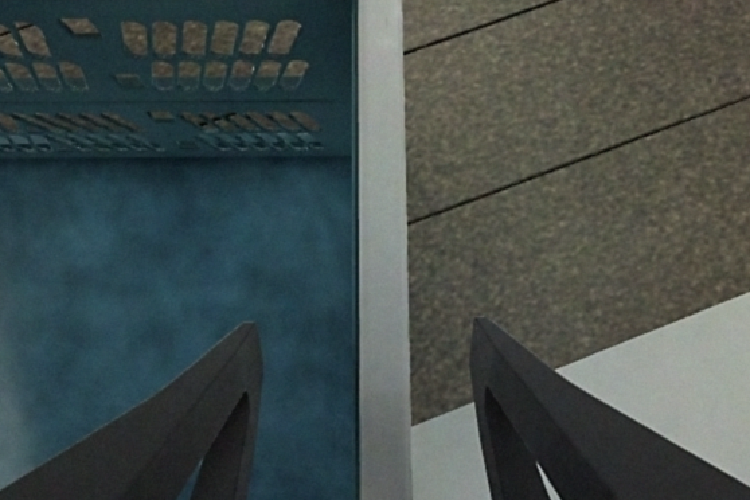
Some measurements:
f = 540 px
how should the end effector move to reach point (711,74), relative to itself
Answer: 7.1 inches to the right, 0.4 inches up, 7.4 inches forward
Q: how far are the fingertips from point (342,215)?
Answer: 5.7 inches
Check whether point (45,213) sits less than 4 inches away from the jaw tips. Reply YES or NO.
Answer: NO
